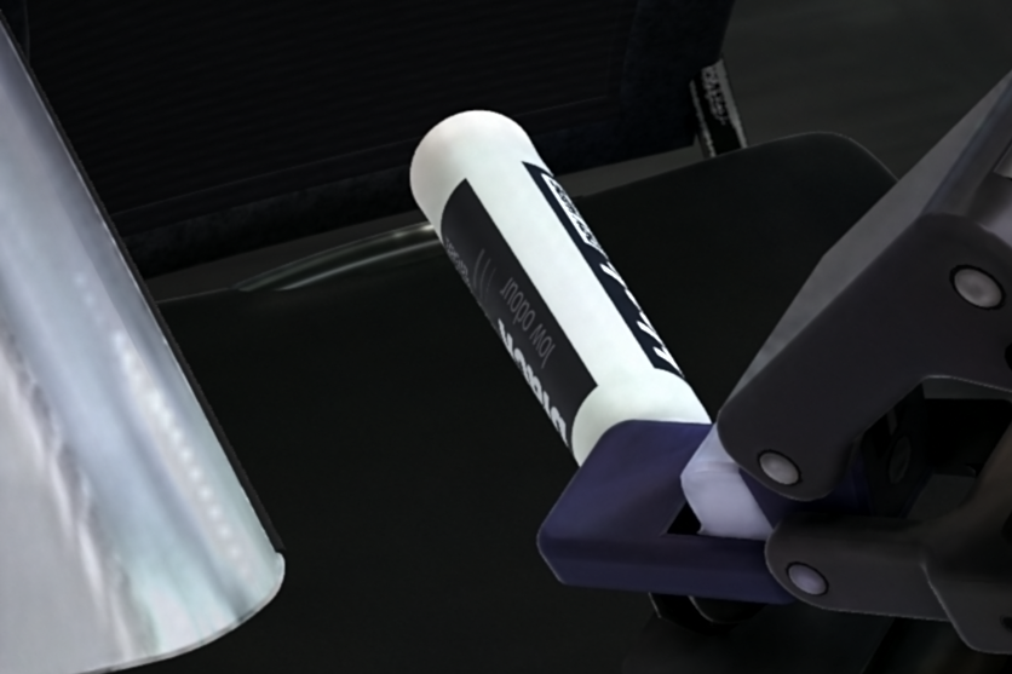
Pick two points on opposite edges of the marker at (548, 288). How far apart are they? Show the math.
Real span ≈ 1.8 cm
Opposite edges: (492, 324), (605, 254)
Span in the image = √((605 − 492)² + (324 − 254)²) = 133 px
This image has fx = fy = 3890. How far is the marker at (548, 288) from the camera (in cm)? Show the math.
Depth = focal length × real span ÷ span in the image = 3890 × 1.8 ÷ 133 = 52.6 cm
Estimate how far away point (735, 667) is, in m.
0.459
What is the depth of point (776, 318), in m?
1.674
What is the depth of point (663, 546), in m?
0.444
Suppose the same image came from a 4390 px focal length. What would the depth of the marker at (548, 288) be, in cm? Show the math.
Depth = focal length × real span ÷ span in the image = 4390 × 1.8 ÷ 133 = 59.4 cm
